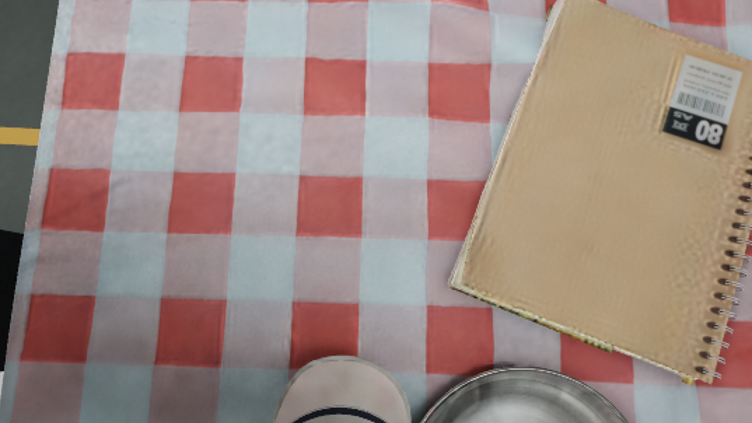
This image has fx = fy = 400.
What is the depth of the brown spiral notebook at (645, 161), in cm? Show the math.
Physical size ≈ 20.7 cm
Edges: (580, 340), (691, 39)
Size in the image = √((691 - 580)² + (340 - 39)²) = 321 px
Distance = focal length · physical size / size in the image = 400 · 20.7 / 321 = 25.8 cm
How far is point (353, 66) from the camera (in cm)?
26.5
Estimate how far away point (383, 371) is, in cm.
19.8
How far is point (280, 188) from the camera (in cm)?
25.5
